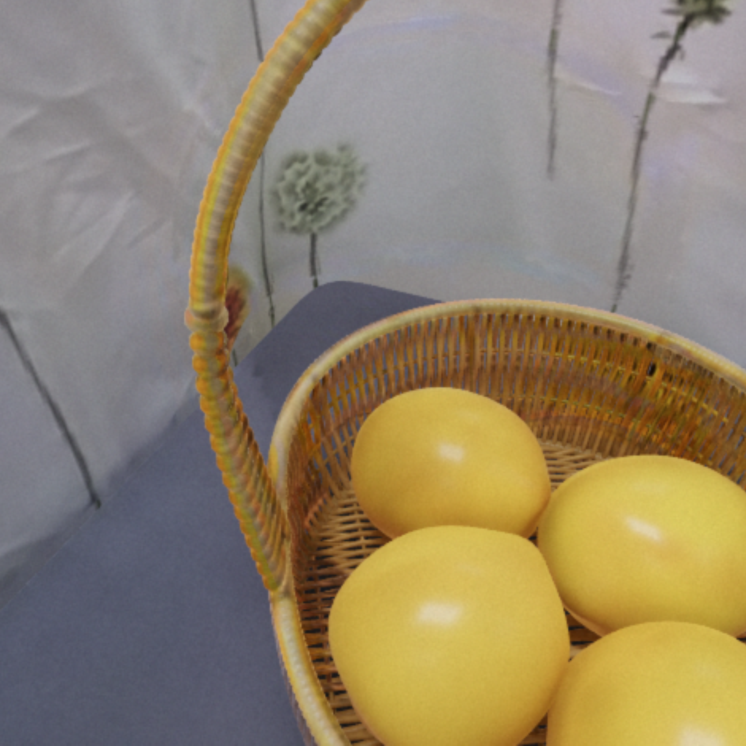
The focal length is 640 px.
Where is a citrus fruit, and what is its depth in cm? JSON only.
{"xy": [456, 622], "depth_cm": 19.7}
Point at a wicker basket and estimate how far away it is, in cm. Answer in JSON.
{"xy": [273, 519], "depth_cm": 21.7}
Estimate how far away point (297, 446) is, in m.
0.296
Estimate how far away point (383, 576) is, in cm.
21.6
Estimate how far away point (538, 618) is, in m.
0.202
